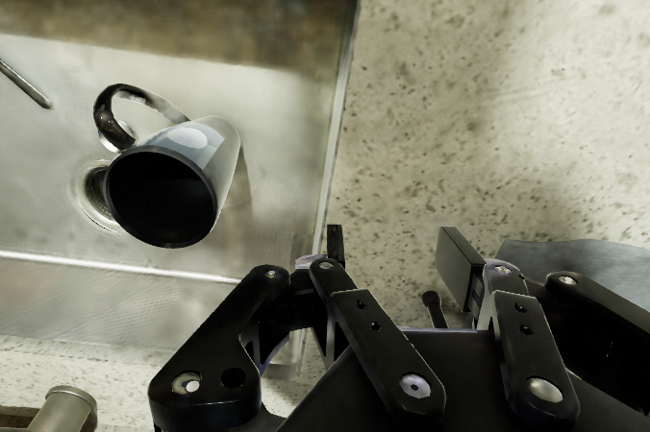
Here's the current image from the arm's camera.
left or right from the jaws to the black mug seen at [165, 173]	Left
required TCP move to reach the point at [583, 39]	Right by 124 mm, up by 96 mm, forward by 85 mm
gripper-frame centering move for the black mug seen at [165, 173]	Left by 187 mm, down by 14 mm
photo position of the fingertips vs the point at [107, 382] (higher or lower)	Higher
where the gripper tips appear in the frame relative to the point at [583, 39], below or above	Below
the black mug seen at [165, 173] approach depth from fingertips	175 mm
